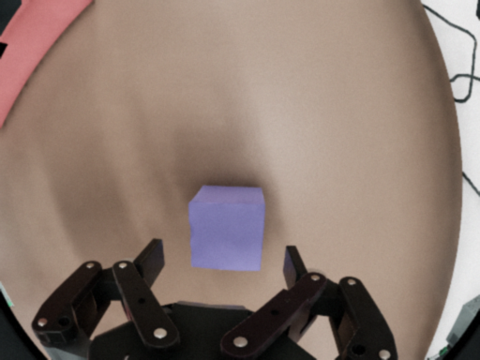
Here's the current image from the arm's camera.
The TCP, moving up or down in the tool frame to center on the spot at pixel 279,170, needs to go 4.9 centimetres up.
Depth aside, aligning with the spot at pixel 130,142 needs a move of 10.8 centimetres left and 7.9 centimetres up.
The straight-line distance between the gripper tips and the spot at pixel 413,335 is 43.5 centimetres.
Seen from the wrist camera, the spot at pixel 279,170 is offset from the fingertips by 5.0 centimetres right.
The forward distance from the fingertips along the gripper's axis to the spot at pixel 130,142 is 7.5 centimetres.
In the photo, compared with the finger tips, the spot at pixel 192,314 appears lower.
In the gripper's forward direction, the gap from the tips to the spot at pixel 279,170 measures 7.4 centimetres.
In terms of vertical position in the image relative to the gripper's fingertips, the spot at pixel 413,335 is further down.
